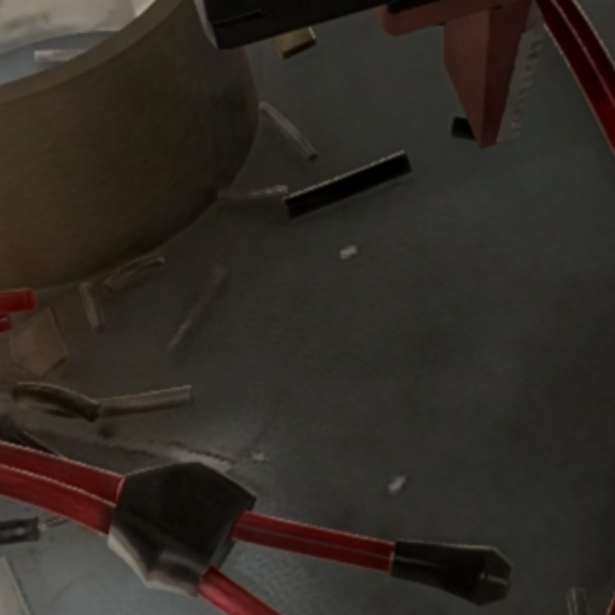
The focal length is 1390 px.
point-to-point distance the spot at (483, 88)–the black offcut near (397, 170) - 49 mm
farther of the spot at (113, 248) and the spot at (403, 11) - the spot at (113, 248)
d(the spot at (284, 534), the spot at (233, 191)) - 87 mm
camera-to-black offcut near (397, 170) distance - 270 mm
